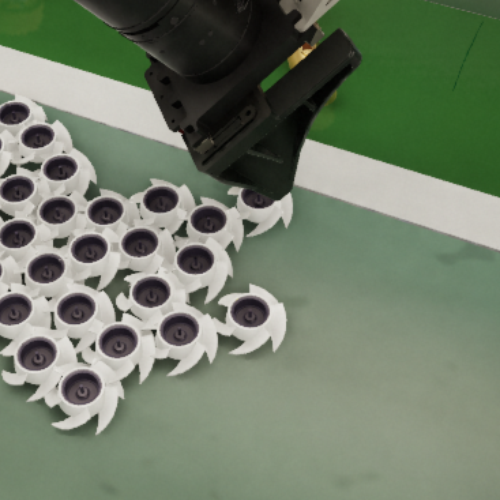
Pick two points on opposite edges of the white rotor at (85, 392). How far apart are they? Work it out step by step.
Real size ~ 4.0 cm
Edge pixels: (70, 429), (98, 361)
Apparent size = sqrt((98 - 70)**2 + (429 - 361)**2) = 74 px
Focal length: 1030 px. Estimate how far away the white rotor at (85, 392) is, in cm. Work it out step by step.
Distance from the camera = focal length * real size / apparent size = 1030 * 4.0 / 74 = 55.7 cm
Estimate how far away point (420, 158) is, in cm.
68.9
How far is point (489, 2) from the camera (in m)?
0.792
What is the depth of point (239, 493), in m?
0.533
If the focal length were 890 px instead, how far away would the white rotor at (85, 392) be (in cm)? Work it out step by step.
Distance from the camera = focal length * real size / apparent size = 890 * 4.0 / 74 = 48.1 cm
